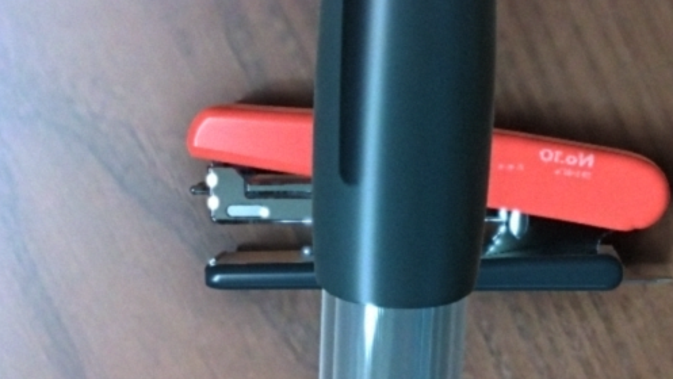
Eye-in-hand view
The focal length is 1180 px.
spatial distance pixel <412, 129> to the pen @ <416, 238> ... 0.7 centimeters
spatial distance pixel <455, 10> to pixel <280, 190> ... 18.9 centimeters
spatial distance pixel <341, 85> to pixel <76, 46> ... 21.4 centimeters
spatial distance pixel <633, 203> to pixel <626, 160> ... 0.9 centimeters
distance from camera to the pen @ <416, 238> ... 7.4 centimeters
